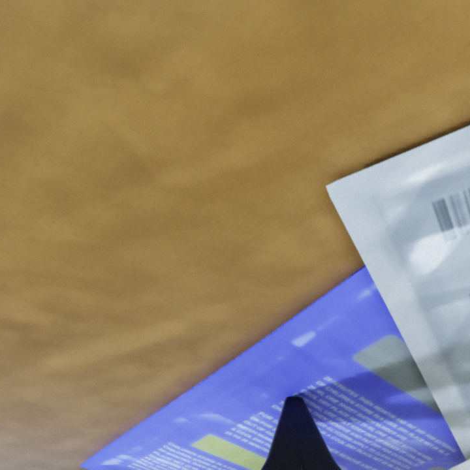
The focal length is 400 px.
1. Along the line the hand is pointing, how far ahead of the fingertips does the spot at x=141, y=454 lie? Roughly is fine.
About 1cm.
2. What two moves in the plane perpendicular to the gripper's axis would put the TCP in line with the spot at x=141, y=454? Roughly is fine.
6cm to the left, 3cm down.
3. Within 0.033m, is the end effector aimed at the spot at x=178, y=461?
No.
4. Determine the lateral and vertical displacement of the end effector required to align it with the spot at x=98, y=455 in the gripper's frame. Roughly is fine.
7cm to the left, 4cm down.
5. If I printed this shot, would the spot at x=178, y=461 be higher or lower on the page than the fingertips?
Lower.
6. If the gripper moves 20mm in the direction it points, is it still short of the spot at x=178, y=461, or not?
No.
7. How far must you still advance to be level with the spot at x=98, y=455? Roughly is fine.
About 1cm.
